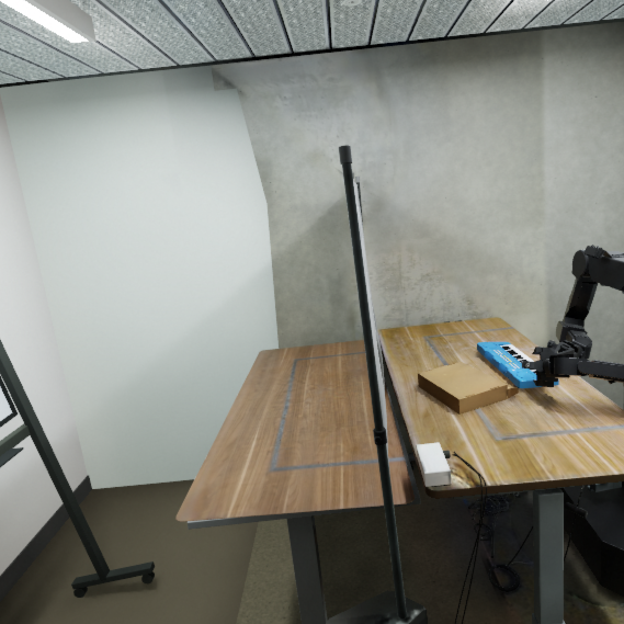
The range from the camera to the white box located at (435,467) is 1.2m.
